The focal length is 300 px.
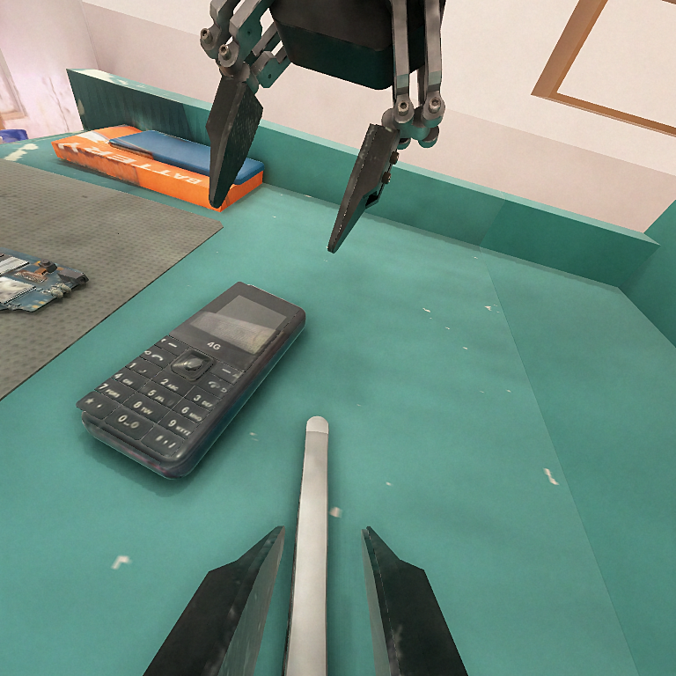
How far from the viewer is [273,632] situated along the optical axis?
0.103m

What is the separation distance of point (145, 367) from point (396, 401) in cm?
14.0

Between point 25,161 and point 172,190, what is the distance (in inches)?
5.97

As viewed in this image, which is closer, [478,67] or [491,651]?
[491,651]

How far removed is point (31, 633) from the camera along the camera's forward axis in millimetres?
92

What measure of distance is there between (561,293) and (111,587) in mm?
449

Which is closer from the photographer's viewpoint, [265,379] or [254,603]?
[254,603]

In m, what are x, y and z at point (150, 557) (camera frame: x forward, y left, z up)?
(0.110, 0.070, -0.082)

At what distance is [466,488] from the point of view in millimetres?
155

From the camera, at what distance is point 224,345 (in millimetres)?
168

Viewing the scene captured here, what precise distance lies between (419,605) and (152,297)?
22.2cm

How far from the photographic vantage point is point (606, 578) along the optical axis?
138 millimetres

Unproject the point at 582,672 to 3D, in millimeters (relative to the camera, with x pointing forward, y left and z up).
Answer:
(112, -93, -127)

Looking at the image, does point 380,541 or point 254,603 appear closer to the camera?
point 254,603

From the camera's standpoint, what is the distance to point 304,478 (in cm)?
13.6

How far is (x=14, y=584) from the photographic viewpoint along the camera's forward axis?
0.322 ft

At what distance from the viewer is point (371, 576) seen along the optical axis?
0.075 metres
